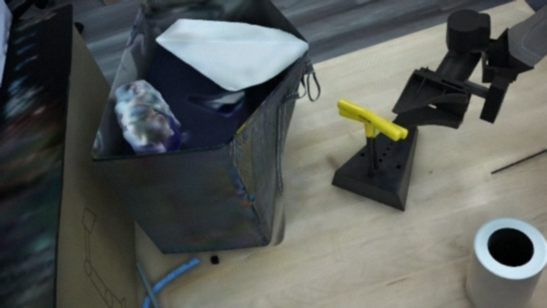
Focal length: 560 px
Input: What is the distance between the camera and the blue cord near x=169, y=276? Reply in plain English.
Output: In camera coordinates, the blue cord near x=169, y=276 has a depth of 1.060 meters.
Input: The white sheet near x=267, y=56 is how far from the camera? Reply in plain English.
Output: From where the picture was taken, the white sheet near x=267, y=56 is about 0.950 meters away.
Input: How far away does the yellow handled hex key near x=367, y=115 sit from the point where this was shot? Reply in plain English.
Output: The distance from the camera to the yellow handled hex key near x=367, y=115 comes out to 0.938 meters.
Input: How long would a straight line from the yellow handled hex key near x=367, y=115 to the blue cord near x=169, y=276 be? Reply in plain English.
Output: The distance of the yellow handled hex key near x=367, y=115 from the blue cord near x=169, y=276 is about 0.476 meters.
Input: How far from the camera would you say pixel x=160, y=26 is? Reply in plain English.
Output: Pixel x=160, y=26 lies at roughly 1.136 meters from the camera.
